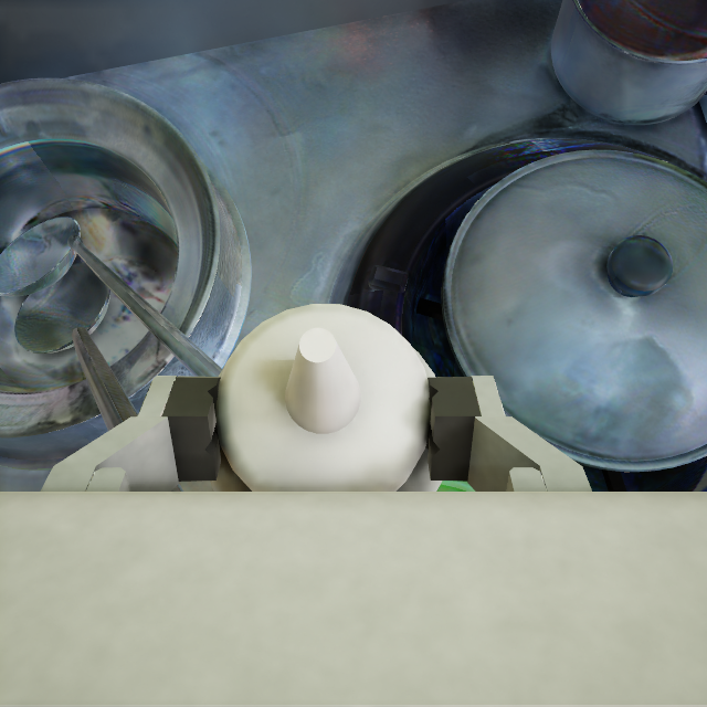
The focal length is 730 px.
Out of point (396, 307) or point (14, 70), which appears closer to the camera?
point (396, 307)

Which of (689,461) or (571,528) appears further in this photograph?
(689,461)

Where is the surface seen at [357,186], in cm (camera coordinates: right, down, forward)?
(0.4, -15.6, 67.8)

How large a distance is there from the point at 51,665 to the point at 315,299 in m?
0.56

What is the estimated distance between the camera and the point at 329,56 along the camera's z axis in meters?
0.72

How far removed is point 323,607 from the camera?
0.10 m

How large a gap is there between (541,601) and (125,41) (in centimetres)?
72.4

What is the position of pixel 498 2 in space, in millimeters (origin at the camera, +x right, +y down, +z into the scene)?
(148, -357, 740)

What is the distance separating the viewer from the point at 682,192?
1.783 feet

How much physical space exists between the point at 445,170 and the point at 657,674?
59.2cm

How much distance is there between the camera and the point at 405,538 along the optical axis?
0.11 metres

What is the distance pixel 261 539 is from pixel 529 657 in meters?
0.04

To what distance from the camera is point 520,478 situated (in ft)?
0.43

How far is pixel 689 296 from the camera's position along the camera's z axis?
19.62 inches

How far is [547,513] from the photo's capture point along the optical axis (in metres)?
0.11

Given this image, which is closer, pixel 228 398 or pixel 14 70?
pixel 228 398

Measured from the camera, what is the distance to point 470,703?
0.284 ft
